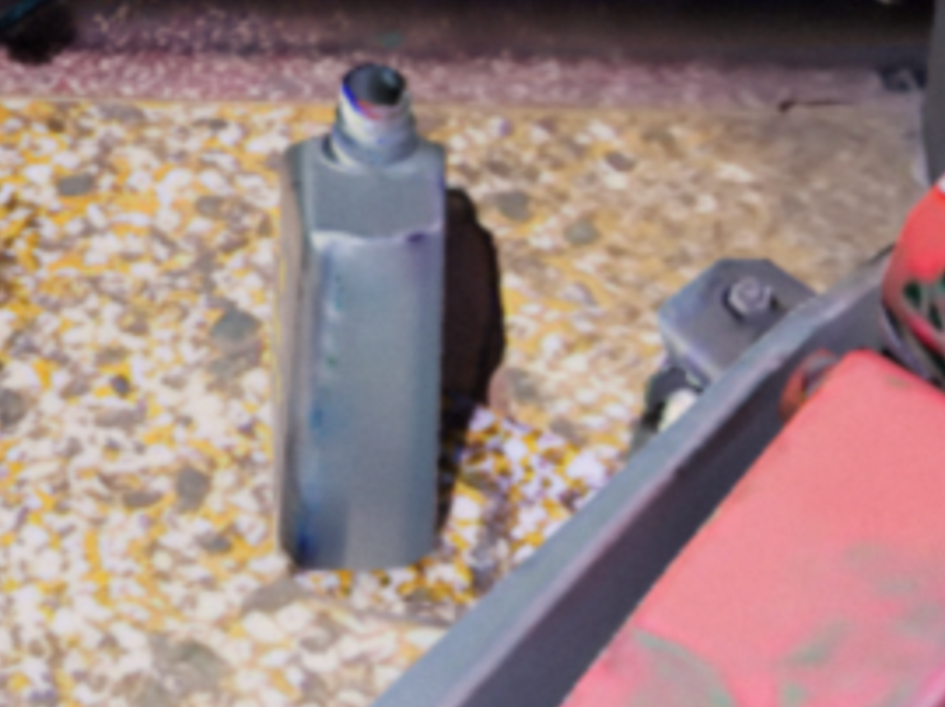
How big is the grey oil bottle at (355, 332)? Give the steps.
True size ~ 21.3 cm
Edges: (348, 570), (365, 63)
Size in the image = sqrt((365 - 348)**2 + (570 - 63)**2) = 507 px
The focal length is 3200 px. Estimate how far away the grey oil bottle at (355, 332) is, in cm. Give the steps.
Depth = focal length * true size / size in the image = 3200 * 21.3 / 507 = 134.4 cm
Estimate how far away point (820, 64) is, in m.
1.602
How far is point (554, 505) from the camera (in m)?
1.413
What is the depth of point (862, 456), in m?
1.249
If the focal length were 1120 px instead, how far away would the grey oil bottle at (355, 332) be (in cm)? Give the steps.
Depth = focal length * true size / size in the image = 1120 * 21.3 / 507 = 47.1 cm
